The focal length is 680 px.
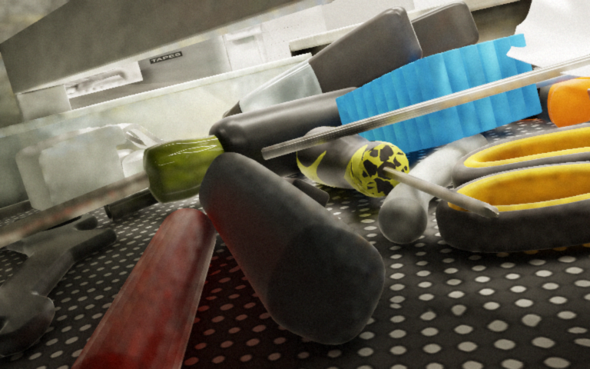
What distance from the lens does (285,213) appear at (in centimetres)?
12.9

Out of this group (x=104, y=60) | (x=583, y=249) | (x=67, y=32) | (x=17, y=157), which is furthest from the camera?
(x=17, y=157)

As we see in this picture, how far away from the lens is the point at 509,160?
182 mm

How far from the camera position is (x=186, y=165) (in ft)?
0.856

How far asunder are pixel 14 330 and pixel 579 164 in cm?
13.4

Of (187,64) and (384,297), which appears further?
(187,64)

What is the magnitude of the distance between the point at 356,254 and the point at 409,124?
0.129 metres

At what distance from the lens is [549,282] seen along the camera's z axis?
0.405 ft

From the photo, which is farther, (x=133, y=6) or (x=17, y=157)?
(x=17, y=157)

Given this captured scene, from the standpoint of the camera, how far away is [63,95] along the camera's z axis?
16.50 inches

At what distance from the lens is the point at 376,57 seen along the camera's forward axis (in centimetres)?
30.3

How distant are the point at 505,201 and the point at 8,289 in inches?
5.38

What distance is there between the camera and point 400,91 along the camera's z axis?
9.20 inches

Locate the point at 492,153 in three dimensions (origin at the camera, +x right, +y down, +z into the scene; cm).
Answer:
(5.8, -0.9, 19.8)

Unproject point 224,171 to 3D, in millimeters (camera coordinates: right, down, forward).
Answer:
(-20, -4, 189)

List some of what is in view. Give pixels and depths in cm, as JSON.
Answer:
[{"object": "red cylinder", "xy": [164, 263], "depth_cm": 13.8}, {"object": "long steel rod", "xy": [326, 136], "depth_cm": 22.3}]

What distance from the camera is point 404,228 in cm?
15.8
